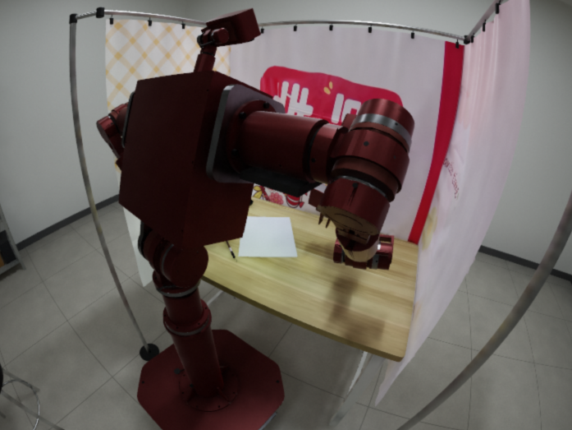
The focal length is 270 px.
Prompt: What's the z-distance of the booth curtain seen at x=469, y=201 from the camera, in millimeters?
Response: Approx. 485 millimeters

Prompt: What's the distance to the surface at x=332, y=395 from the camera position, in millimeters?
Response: Approx. 1108 millimeters

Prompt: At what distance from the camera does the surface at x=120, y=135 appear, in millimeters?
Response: Approx. 706 millimeters

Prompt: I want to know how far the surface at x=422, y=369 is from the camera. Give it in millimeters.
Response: Approx. 1216 millimeters

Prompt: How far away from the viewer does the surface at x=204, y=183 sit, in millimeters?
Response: Approx. 423 millimeters

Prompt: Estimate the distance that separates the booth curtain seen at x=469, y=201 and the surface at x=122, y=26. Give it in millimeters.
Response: Approx. 1102 millimeters

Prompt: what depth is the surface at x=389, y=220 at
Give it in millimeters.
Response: Approx. 1067 millimeters

